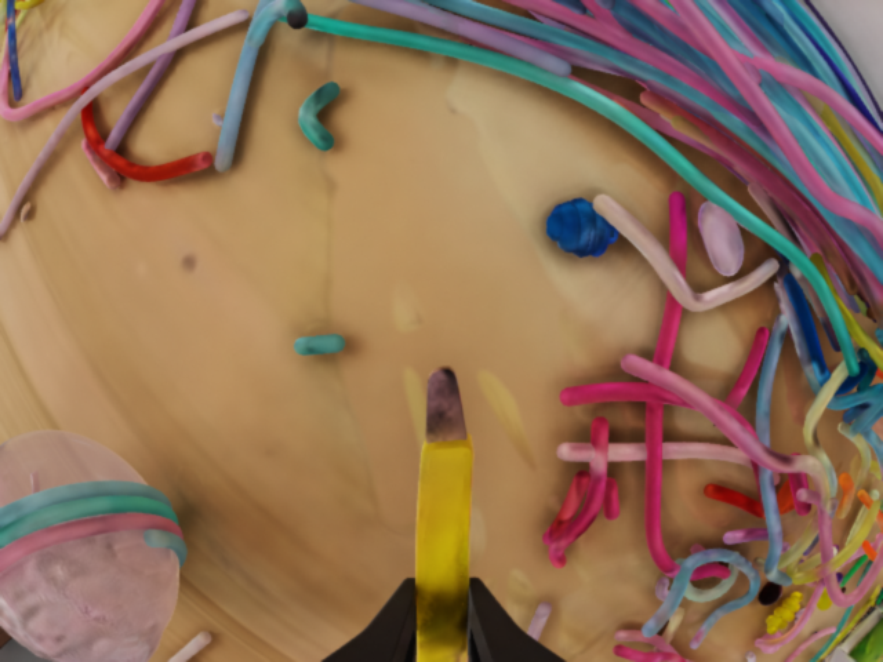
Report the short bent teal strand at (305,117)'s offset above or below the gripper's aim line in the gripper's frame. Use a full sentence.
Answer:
The up/down move of the end effector in its own frame that lines it up with the short bent teal strand at (305,117) is 6 inches up.
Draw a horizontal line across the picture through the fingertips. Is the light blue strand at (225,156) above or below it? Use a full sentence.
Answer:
The light blue strand at (225,156) appears above the fingertips in the picture.
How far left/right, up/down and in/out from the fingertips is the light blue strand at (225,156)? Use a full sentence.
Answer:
Along the gripper's own axes, the light blue strand at (225,156) is offset from the fingertips by 3 inches left, 5 inches up and 2 inches forward.
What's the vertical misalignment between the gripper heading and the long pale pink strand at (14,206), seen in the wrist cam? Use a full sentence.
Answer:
The vertical component of the long pale pink strand at (14,206)'s offset from the gripper axis, in the wrist image, is 5 inches up.
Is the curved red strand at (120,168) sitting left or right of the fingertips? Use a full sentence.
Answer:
Compared with the jaws, the curved red strand at (120,168) is off to the left.
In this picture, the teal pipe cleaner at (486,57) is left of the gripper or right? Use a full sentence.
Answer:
Relative to my fingers, the teal pipe cleaner at (486,57) is on my right.
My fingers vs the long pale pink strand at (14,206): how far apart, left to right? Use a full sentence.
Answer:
Laterally, the long pale pink strand at (14,206) lies away from the gripper tips by 9 inches left.
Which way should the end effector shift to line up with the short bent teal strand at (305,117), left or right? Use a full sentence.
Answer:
Relative to my fingers, the short bent teal strand at (305,117) is on my left.
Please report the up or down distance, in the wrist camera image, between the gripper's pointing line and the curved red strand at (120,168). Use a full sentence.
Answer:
Measured in the wrist cam image, the curved red strand at (120,168)'s vertical distance from the end effector's aim line is 5 inches up.
